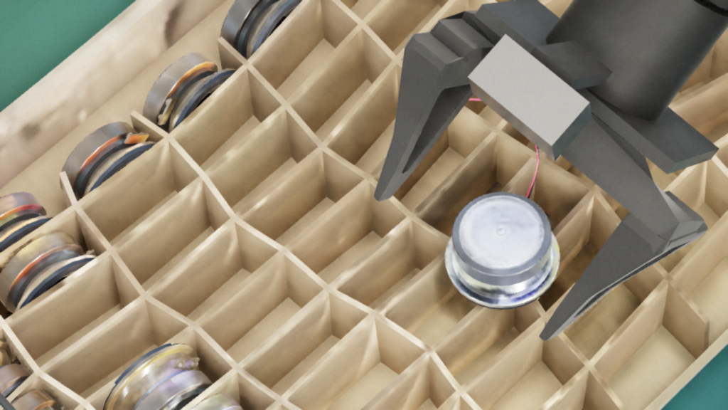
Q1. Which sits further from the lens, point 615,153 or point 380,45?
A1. Point 380,45.

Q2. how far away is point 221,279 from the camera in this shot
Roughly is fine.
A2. 136 cm.

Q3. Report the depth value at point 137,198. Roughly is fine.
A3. 137 cm.

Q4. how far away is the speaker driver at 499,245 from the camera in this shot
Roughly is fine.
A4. 128 cm.

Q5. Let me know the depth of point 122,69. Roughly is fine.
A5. 141 cm.

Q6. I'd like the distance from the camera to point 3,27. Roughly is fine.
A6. 145 cm.

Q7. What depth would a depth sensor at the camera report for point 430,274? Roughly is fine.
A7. 131 cm.

